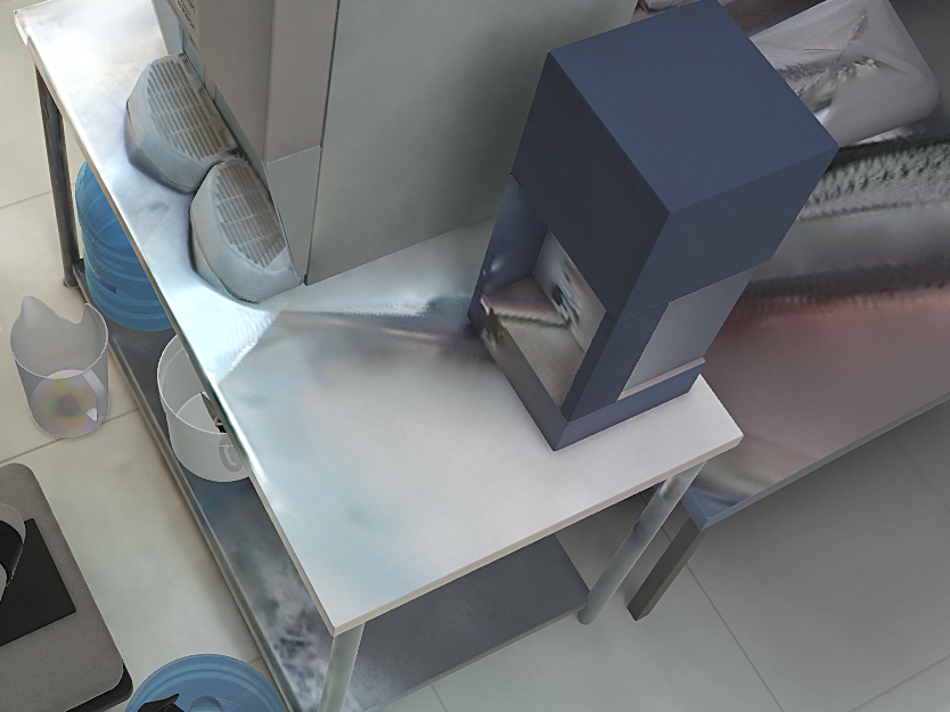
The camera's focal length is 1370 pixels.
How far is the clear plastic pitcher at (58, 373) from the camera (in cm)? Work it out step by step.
Actual span ≈ 25.2 cm
Endpoints: (58, 315), (60, 437)
Apparent span = √((60 - 58)² + (437 - 315)²) = 122 px
Depth = focal length × actual span / apparent span = 1370 × 25.2 / 122 = 283.0 cm
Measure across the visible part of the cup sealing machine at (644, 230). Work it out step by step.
Actual span ≈ 36.0 cm
Endpoints: (517, 152), (742, 291)
Apparent span = √((742 - 517)² + (291 - 152)²) = 264 px
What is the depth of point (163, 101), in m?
2.179
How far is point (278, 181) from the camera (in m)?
1.827
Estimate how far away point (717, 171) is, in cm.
153.9
